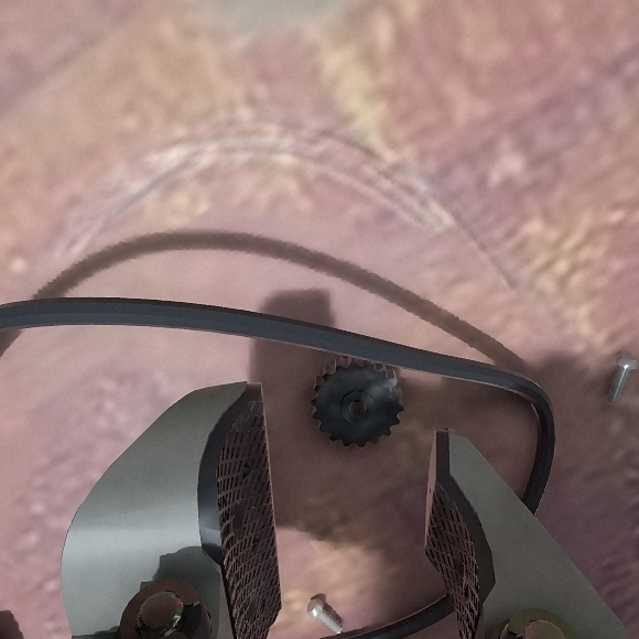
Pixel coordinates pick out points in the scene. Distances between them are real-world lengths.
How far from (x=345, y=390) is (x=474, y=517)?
0.044 metres

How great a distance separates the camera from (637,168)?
12.0cm

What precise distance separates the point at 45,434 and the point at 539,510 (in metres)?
0.124

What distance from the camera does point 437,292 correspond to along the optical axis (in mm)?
129

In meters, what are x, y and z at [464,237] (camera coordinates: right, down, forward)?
(0.032, -0.018, 0.125)

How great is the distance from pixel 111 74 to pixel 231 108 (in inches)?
1.00

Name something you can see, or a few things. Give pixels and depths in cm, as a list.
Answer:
- small black gear (367, 376): 12.8 cm

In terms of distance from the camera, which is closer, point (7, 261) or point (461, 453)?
point (461, 453)

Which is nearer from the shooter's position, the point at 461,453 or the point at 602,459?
the point at 461,453

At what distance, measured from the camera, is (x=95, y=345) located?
0.134 m

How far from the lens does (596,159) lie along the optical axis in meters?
0.120

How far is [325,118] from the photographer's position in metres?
0.119

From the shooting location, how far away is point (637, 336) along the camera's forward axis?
0.427 ft

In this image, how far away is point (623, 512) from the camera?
14.3 cm

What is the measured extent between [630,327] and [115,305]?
0.111m

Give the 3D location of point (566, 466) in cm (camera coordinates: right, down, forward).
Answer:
(6.1, 3.6, 14.0)

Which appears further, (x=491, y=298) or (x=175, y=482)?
(x=491, y=298)

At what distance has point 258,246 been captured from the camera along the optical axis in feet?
0.416
